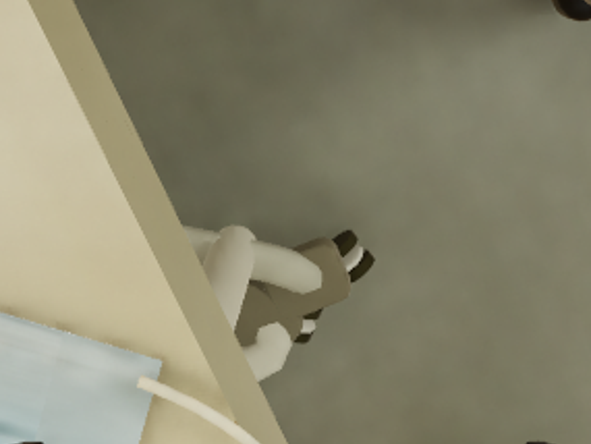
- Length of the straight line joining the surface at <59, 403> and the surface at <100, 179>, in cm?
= 5.2
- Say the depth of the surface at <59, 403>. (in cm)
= 18.3
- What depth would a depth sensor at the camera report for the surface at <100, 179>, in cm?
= 16.8
